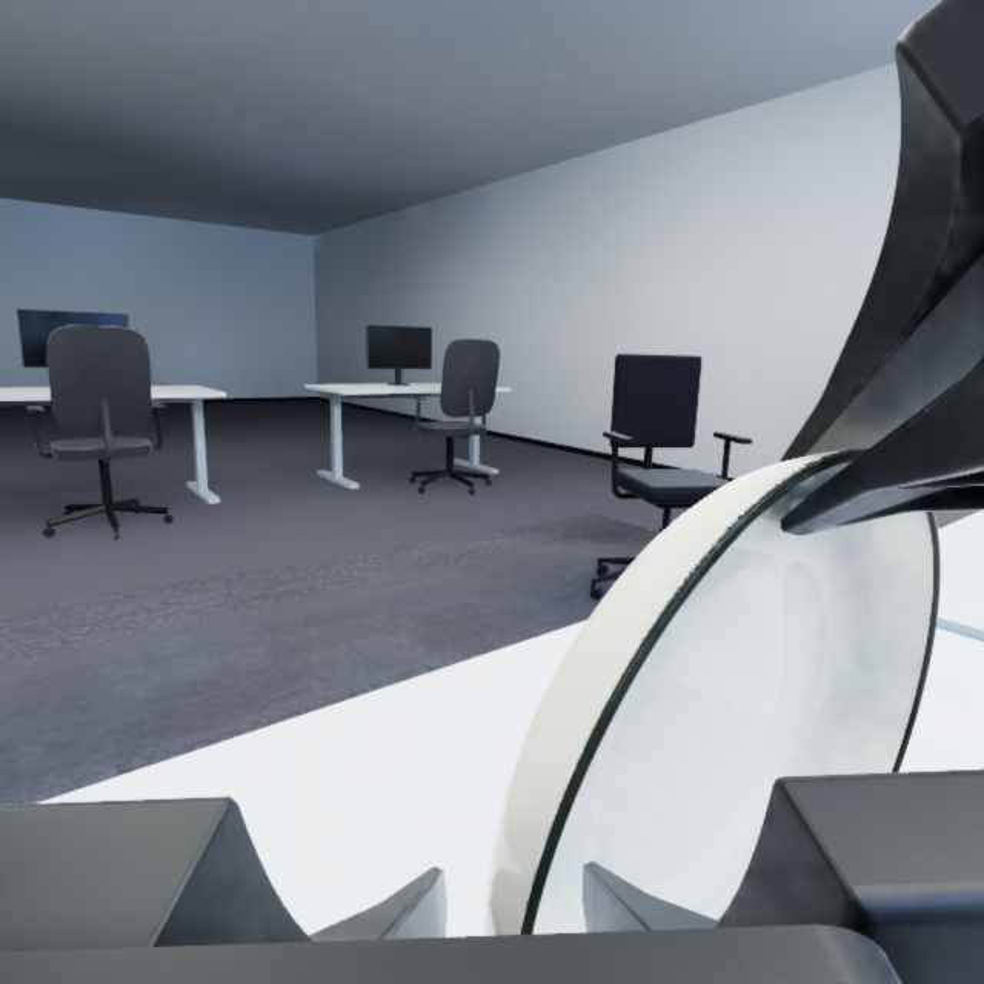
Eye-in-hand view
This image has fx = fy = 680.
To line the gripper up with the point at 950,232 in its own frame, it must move 129 millimetres up.
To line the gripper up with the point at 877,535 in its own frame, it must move 43 millimetres up.
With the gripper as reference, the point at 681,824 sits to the right.
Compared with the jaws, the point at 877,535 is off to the right.
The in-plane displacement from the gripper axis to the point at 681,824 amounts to 50 millimetres right and 30 millimetres down.
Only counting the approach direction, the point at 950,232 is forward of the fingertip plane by 6 millimetres.
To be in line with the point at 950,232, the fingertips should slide 65 millimetres right.
